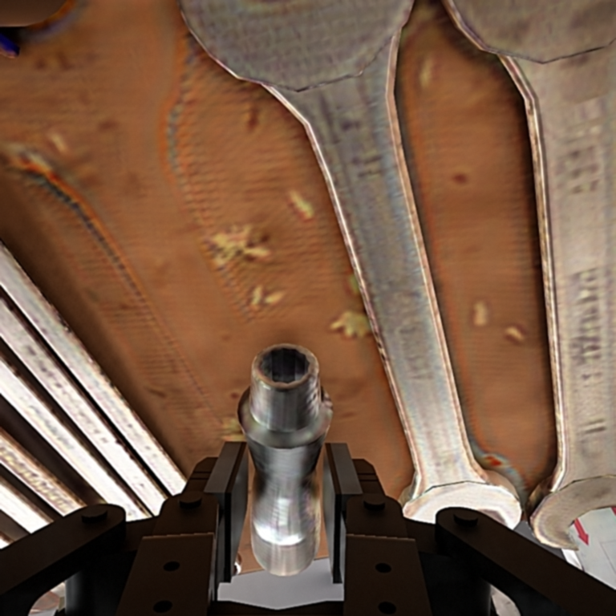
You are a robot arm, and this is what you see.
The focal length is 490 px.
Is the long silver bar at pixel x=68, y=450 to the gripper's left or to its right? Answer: left
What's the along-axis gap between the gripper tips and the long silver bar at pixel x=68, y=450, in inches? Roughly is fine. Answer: 1 in
